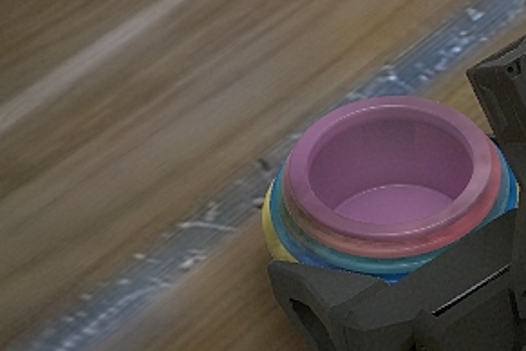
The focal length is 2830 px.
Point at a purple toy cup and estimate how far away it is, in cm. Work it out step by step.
Location: (344, 170)
Opposite edges: (287, 169), (491, 169)
Apparent size = 491 - 287 = 204 px
Real size ≈ 6.5 cm
Depth = focal length × real size / apparent size = 2830 × 6.5 / 204 = 90.2 cm
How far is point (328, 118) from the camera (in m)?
0.921
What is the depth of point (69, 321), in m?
0.951
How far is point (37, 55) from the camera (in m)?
1.054
